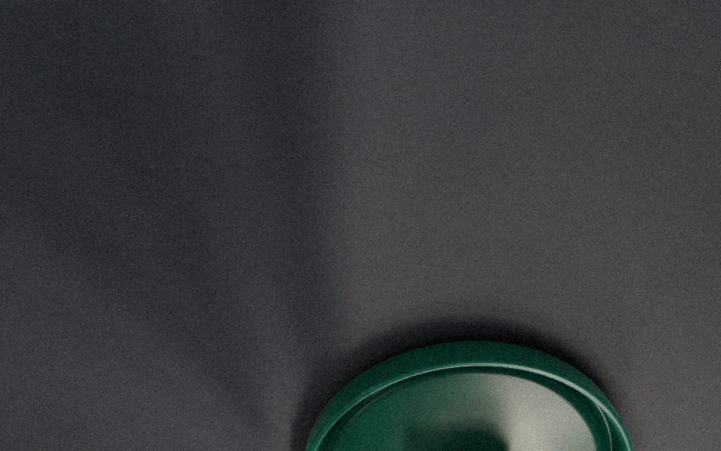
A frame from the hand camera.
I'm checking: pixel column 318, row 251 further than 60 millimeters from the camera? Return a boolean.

True

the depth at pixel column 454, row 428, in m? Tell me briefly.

The camera sees pixel column 454, row 428 at a depth of 0.153 meters.

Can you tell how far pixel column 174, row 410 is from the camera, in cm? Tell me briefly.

The camera is separated from pixel column 174, row 410 by 15.5 centimeters.

